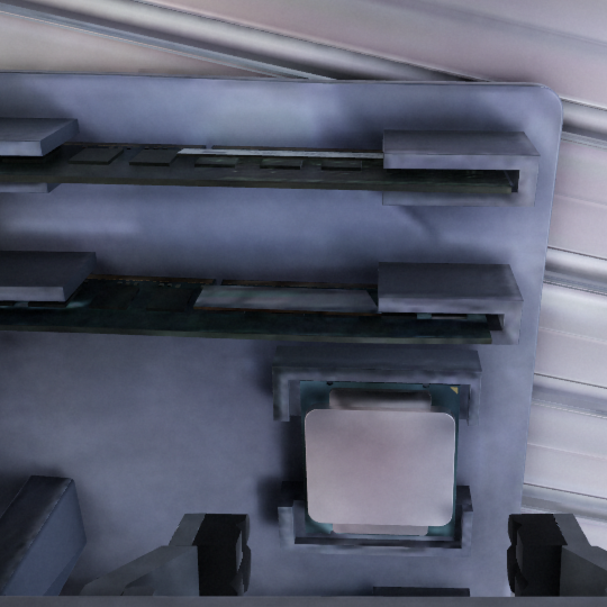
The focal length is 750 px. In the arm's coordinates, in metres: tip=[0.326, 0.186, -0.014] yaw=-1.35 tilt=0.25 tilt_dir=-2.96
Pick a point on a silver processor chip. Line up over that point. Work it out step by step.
Silver processor chip: at (401, 455)
Going straight down, the gripper lands at: (379, 443)
Error right in the picture ~ 0.006 m
Error up in the picture ~ -0.004 m
Picture right, in the arm's axes = (cos(yaw), sin(yaw)) = (cos(-1.35), sin(-1.35)) = (0.219, -0.976)
Picture up, in the arm's axes = (-sin(yaw), cos(yaw)) = (0.976, 0.219)
Move = error right * picture right + error up * picture up = 0.006 * (0.219, -0.976) + (-0.004) * (0.976, 0.219) = (-0.003, -0.007) m
Target = tip + move = (0.326, 0.186) + (-0.003, -0.007) = (0.323, 0.179) m
Distance to move = sqrt((-0.003)**2 + (-0.007)**2) = 0.008 m
Lined up before moving (within 0.02 m)? 0.008 < 0.02, so yes
